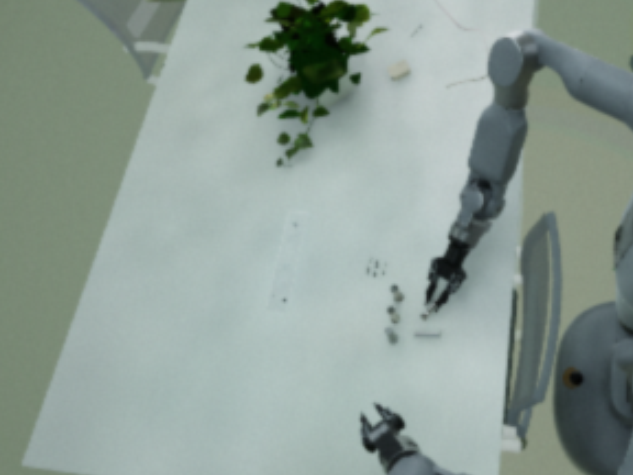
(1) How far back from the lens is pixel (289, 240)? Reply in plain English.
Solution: The depth is 190 centimetres.
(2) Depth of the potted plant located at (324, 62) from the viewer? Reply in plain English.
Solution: Depth: 193 centimetres.
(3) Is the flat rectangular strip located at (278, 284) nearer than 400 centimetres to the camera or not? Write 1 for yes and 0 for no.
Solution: 1
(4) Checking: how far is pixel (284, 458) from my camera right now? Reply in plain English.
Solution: Looks like 165 centimetres.
